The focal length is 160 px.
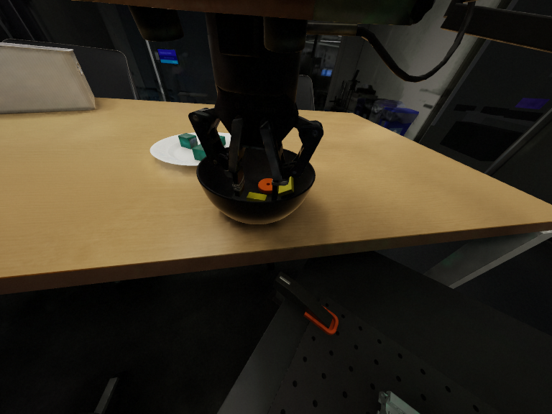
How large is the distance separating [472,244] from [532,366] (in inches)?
12.22

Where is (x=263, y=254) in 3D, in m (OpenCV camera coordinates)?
(-0.017, 0.063, 0.217)

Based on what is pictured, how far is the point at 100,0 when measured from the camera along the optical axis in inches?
2.53

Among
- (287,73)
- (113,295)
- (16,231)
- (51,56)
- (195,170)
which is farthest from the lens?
(113,295)

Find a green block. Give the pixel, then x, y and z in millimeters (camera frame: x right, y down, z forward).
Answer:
[192, 143], at (-212, -161, 412)

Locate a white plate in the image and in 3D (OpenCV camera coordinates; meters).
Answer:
(174, 155), at (-0.239, -0.121, 0.383)

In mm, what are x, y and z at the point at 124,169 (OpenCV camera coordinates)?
(-303, -74, 326)

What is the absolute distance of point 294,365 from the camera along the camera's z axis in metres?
0.199

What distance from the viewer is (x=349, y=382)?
7.56 inches

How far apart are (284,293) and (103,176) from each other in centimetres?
38.9

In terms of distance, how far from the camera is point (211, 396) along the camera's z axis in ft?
2.503

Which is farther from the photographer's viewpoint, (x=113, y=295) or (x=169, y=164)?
(x=113, y=295)

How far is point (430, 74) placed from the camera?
14.8 cm

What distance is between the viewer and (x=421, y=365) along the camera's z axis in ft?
0.683

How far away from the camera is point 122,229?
21.9 centimetres

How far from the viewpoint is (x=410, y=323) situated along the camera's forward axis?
256 millimetres

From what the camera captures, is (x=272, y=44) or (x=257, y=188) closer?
(x=272, y=44)

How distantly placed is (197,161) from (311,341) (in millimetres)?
396

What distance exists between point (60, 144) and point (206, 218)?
458mm
